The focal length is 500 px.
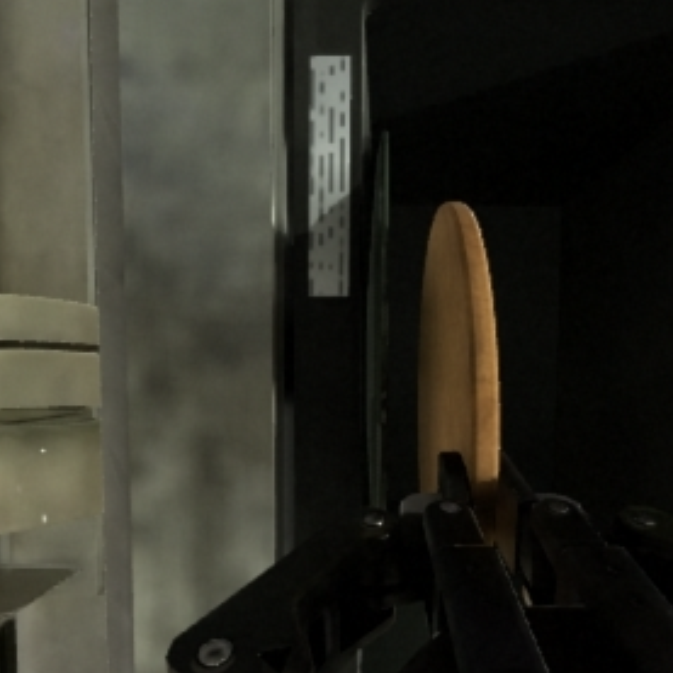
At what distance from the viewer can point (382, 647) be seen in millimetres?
330

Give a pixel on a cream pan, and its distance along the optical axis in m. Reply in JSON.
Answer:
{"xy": [64, 370], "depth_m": 0.620}

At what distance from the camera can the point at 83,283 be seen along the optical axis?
2.924ft

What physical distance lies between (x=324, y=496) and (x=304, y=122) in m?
0.210

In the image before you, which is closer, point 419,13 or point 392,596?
point 392,596

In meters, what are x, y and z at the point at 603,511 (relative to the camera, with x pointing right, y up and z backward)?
(0.287, -0.189, -0.494)

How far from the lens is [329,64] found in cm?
29.3

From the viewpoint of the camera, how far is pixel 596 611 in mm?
79

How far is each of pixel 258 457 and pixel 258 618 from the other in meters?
0.173

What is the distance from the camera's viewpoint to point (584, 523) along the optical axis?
10.8cm

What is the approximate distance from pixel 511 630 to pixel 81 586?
1.009 metres

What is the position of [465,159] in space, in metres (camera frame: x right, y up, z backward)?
(0.136, 0.174, -0.523)

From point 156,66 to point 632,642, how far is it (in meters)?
0.294

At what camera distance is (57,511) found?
0.636m

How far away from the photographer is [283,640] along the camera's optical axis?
78mm

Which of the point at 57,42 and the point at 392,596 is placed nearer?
the point at 392,596

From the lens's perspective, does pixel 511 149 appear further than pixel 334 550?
Yes

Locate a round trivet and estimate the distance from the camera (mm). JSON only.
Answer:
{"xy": [474, 341], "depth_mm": 145}

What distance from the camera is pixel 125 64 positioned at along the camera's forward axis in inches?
10.55
